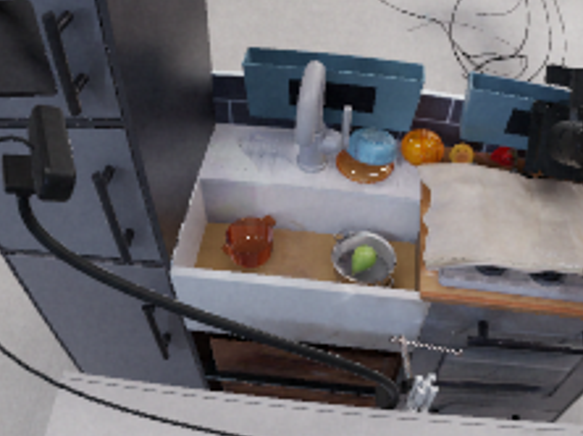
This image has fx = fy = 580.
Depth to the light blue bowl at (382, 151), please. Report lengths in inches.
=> 33.3
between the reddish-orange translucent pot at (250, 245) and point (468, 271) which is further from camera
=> reddish-orange translucent pot at (250, 245)
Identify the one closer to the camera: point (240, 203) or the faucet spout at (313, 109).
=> faucet spout at (313, 109)
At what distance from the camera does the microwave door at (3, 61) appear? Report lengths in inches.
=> 21.4
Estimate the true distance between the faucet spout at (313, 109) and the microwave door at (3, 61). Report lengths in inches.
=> 13.7
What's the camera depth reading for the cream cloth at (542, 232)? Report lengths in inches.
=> 29.2
